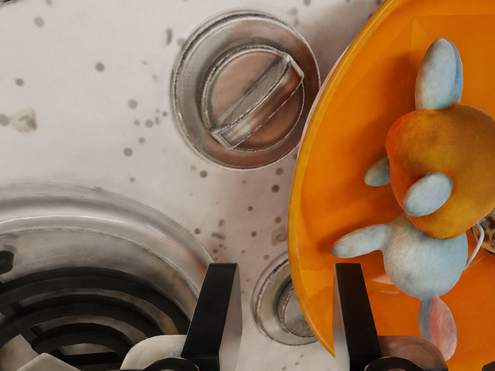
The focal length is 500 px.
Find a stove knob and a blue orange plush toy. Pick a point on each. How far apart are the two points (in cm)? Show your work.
Stove knob: at (252, 96), depth ≈ 16.3 cm
Blue orange plush toy: at (462, 183), depth ≈ 15.3 cm
Difference across the image ≈ 7.2 cm
Depth difference = 16.3 − 15.3 = 1.0 cm
Straight-line distance = √(difference across the image² + depth difference²) = √(7.2² + 1.0²) = 7.3 cm
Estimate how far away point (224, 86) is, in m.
0.162
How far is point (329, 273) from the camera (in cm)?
19.8
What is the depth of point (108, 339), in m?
0.182
